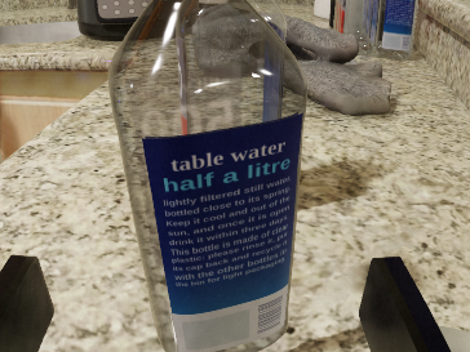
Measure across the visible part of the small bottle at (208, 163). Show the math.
True size ≈ 5.5 cm
Edge pixels: (125, 180), (301, 146)
Apparent size = √((301 - 125)² + (180 - 146)²) = 179 px
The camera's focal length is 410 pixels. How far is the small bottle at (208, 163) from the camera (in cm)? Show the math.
Distance = focal length × true size / apparent size = 410 × 5.5 / 179 = 12.6 cm
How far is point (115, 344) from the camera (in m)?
0.181
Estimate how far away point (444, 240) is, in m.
0.242
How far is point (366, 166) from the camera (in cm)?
32.7
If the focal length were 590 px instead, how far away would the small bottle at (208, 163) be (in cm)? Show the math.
Distance = focal length × true size / apparent size = 590 × 5.5 / 179 = 18.1 cm
